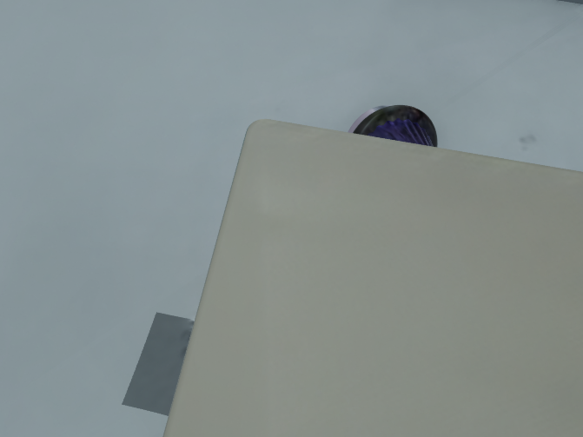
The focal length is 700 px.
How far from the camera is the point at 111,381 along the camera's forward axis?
0.32 meters

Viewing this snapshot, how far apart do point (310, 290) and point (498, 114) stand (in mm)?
225

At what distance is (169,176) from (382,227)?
0.543 ft

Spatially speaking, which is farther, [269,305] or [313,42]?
[313,42]

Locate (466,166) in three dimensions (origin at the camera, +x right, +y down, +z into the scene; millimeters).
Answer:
(65, -19, 259)

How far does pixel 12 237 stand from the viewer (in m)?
0.36

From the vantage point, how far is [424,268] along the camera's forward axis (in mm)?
238

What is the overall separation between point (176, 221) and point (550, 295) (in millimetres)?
197

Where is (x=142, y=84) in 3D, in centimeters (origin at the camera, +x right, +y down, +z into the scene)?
(-8.5, -7.6, 40.8)

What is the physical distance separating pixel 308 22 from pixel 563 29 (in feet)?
0.53

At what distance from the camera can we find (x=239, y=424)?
210 mm

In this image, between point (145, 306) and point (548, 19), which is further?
point (548, 19)

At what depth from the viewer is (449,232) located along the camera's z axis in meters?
0.24

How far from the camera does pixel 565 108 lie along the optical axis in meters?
0.41

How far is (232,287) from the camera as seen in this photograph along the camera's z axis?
23.2 cm

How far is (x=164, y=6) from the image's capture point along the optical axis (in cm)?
43.9

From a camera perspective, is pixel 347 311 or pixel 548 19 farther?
pixel 548 19
